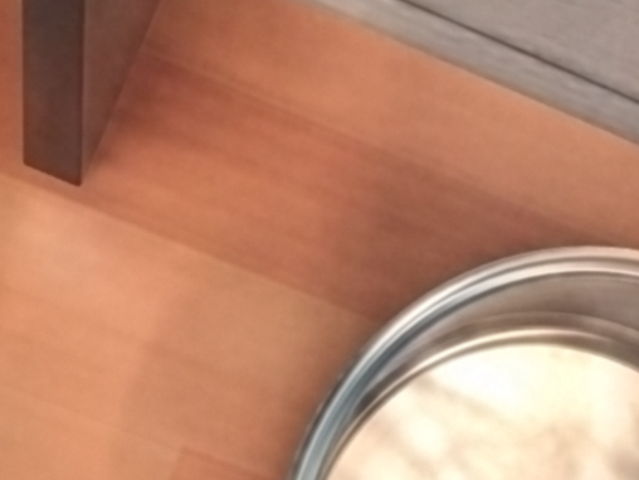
For this image, determine the depth of point <537, 211>.

Point <537, 211> appears at a camera distance of 22.8 centimetres.

point <205, 207> further than 47 centimetres from cam
Write 1 for yes and 0 for no.

0

Estimate the camera's range to point <537, 410>.

The distance between the lens and point <537, 410> is 21.8 centimetres.

how far away is point <154, 105> from the camera in this shot

Seen from the camera, point <154, 105> lies at a depth of 21.9 centimetres.

What's the range from the camera to point <399, 384>?

In camera coordinates, point <399, 384> has a depth of 21.4 centimetres.

How much distance separates the camera from point <28, 382>?

The scene depth at point <28, 382> is 20.4 centimetres.

Estimate the real-world distance between point <205, 207> and point <537, 410>.

The distance from point <205, 207> to point <537, 410> is 6.3 centimetres.

